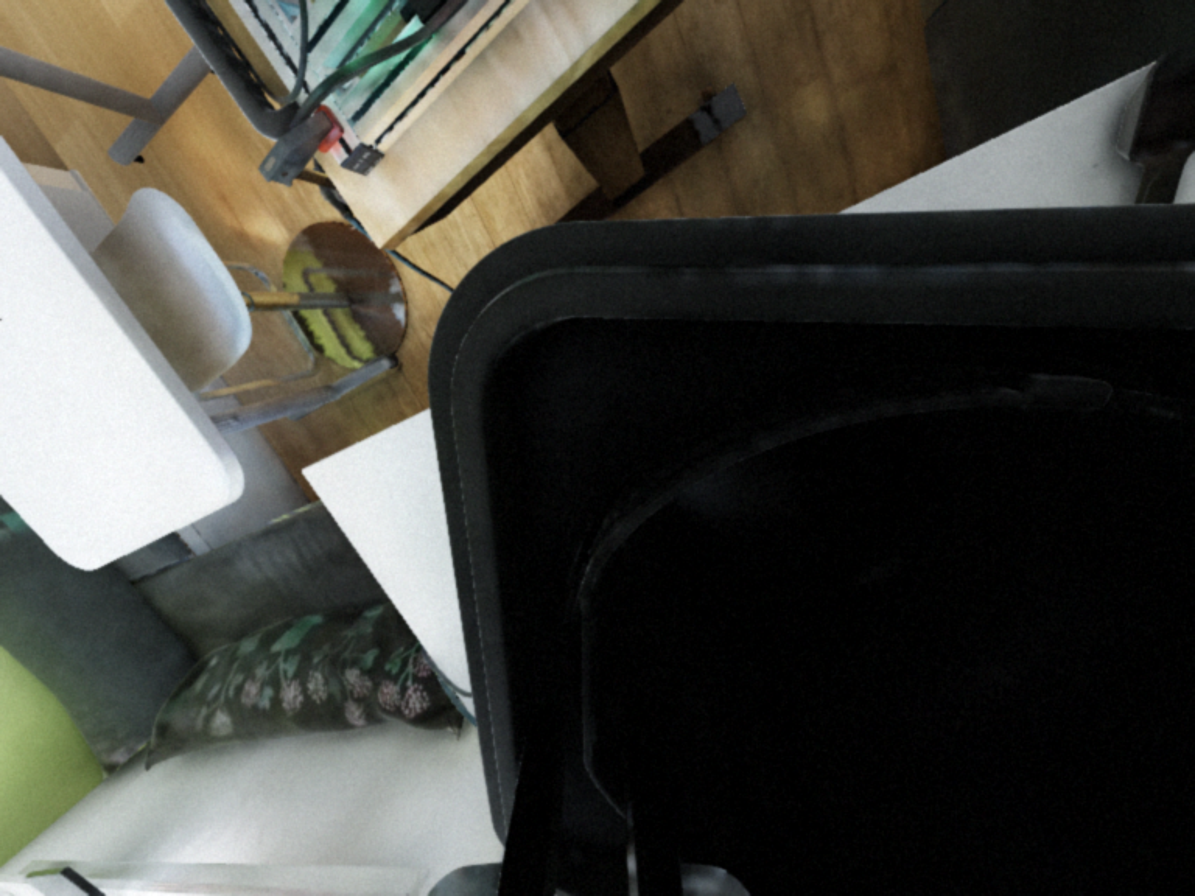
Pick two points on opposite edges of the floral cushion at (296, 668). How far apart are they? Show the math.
True size ≈ 33.8 cm
Edge pixels: (291, 616), (303, 735)
Size in the image = sqrt((303 - 291)^2 + (735 - 616)^2) = 120 px
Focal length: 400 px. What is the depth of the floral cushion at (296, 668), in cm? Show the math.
Distance = focal length * true size / size in the image = 400 * 33.8 / 120 = 112.7 cm
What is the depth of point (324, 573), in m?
1.166
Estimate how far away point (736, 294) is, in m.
0.048
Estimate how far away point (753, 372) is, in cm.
6.5
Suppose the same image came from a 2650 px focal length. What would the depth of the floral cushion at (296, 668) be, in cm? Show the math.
Distance = focal length * true size / size in the image = 2650 * 33.8 / 120 = 746.4 cm
